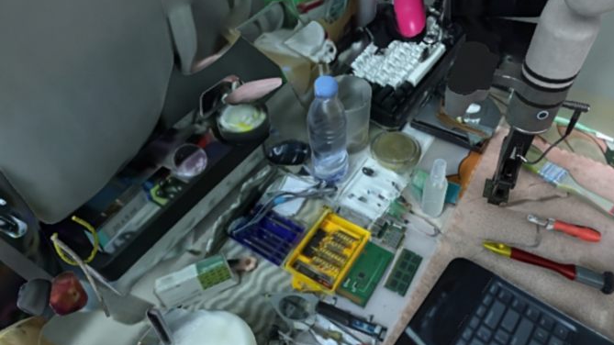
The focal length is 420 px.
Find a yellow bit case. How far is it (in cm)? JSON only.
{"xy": [322, 272], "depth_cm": 57.9}
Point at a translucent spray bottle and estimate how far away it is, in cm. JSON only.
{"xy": [434, 191], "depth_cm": 59.1}
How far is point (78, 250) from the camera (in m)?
0.490
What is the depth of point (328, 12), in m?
0.689
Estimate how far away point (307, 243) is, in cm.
60.2
